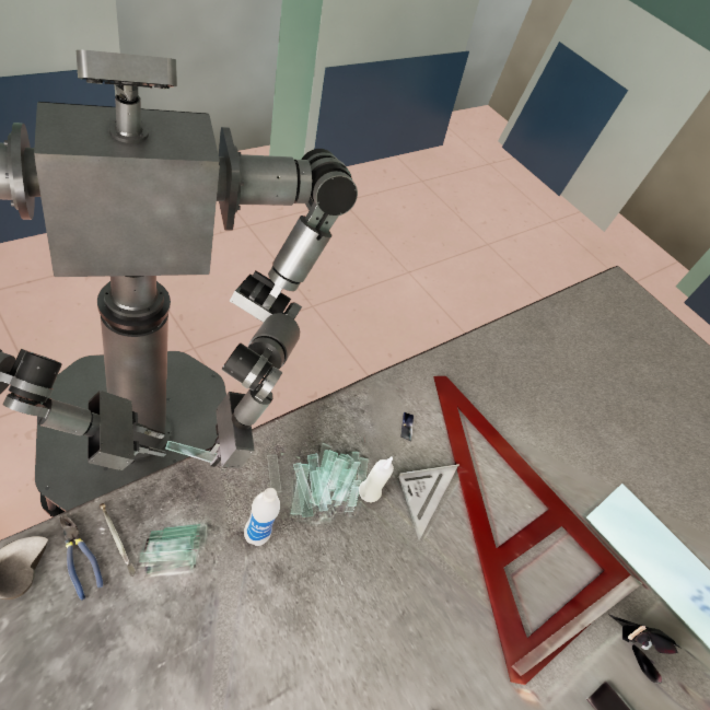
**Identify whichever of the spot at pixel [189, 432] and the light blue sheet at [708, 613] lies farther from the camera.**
the spot at pixel [189, 432]

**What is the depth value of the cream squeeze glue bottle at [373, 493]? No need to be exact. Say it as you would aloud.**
five feet

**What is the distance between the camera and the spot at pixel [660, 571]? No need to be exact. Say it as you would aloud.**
six feet

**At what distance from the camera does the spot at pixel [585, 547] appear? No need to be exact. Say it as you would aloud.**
six feet

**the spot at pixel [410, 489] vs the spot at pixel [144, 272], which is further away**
the spot at pixel [410, 489]

